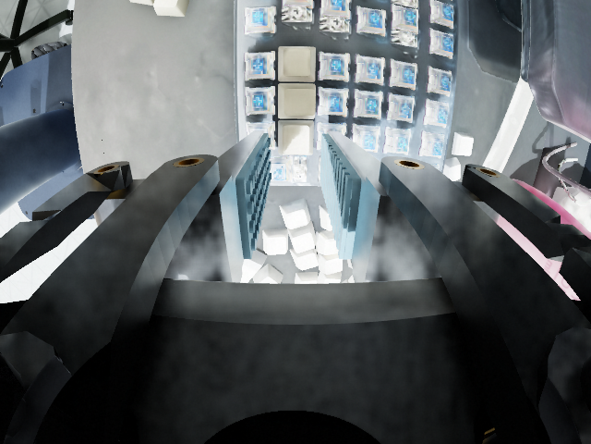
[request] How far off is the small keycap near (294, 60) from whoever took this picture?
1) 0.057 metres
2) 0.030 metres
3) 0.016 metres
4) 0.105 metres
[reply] 4
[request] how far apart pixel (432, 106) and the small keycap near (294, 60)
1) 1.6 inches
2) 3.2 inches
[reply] 2
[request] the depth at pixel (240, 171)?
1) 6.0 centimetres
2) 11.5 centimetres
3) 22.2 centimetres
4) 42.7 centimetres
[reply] 1
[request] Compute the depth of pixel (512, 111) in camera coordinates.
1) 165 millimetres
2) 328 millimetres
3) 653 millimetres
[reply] 1
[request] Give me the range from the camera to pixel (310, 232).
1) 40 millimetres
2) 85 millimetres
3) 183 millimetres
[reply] 3
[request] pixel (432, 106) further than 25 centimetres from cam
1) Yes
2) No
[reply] 2
